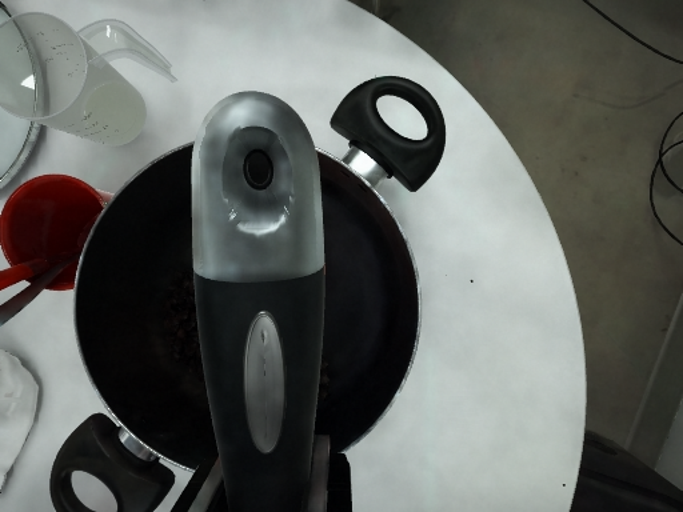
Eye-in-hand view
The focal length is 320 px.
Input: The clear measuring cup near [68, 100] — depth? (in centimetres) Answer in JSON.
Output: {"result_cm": 31.2}
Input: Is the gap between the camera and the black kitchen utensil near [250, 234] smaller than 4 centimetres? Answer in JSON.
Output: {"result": false}
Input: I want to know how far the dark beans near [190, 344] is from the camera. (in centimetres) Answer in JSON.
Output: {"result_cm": 30.4}
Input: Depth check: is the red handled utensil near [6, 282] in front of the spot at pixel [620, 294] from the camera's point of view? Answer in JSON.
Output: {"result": true}
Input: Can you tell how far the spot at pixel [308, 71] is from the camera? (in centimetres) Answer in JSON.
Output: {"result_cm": 32.4}
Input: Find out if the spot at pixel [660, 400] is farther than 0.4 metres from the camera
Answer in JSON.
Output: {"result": true}
